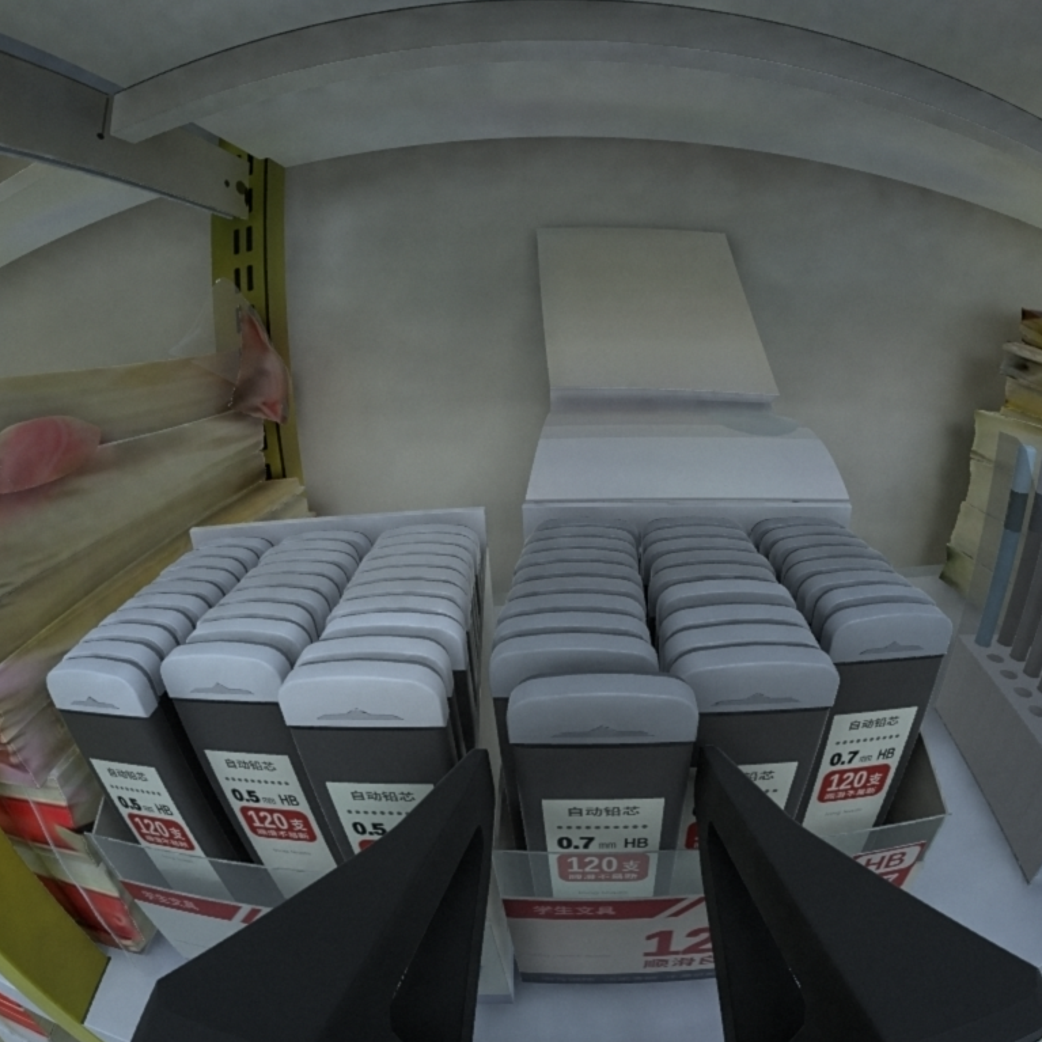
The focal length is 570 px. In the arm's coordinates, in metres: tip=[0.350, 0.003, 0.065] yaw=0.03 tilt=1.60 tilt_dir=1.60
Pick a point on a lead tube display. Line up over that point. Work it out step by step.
Lead tube display: pixel (626, 405)
Where the gripper would land: (597, 969)
Gap right in the image ≈ 0.018 m
Gap up in the image ≈ 0.186 m
Image right, in the arm's axes = (cos(yaw), sin(yaw)) = (cos(0.03), sin(0.03)) = (1.000, 0.030)
Image up, in the arm's axes = (-sin(yaw), cos(yaw)) = (-0.030, 1.000)
Move = gap right × image right + gap up × image up = 0.018 × (1.000, 0.030) + 0.186 × (-0.030, 1.000) = (0.012, 0.187) m
Goal = tip + move = (0.350, 0.003) + (0.012, 0.187) = (0.362, 0.190) m
Length of the move = √(0.012² + 0.187²) = 0.187 m
Lined up to begin with (within 0.02 m)? 0.187 ≥ 0.02, so no
